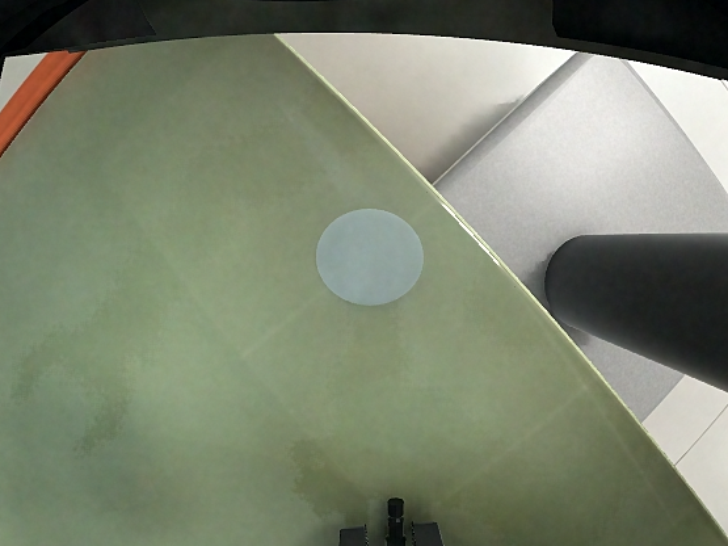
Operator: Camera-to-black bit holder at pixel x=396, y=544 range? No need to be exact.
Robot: about 0.16 m
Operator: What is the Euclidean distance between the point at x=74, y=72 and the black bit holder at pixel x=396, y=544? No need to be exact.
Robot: about 0.20 m
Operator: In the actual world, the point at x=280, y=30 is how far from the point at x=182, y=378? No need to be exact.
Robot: about 0.16 m
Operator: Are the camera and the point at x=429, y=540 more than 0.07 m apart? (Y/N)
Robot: Y
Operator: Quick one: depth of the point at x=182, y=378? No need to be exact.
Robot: about 0.16 m
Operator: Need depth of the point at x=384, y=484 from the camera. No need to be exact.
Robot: about 0.16 m
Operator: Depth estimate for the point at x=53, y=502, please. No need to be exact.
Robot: about 0.17 m
